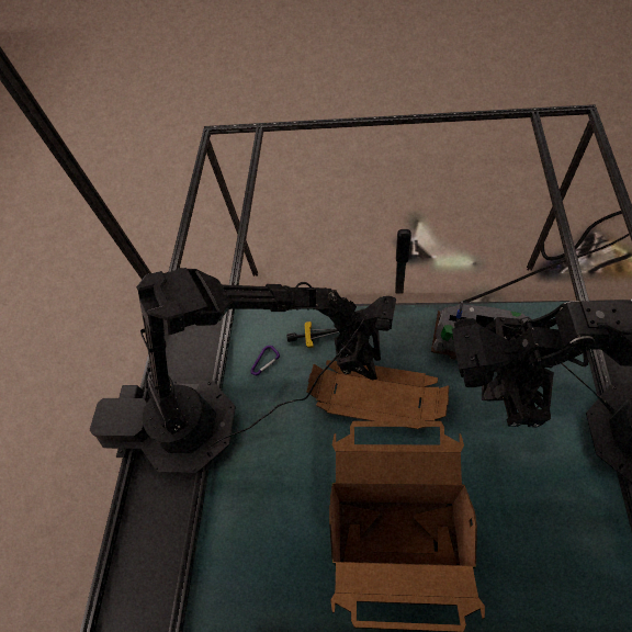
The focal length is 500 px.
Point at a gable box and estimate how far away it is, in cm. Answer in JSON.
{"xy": [388, 561], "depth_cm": 92.2}
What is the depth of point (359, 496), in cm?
93.7
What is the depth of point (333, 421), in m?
1.077
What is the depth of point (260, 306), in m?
0.859
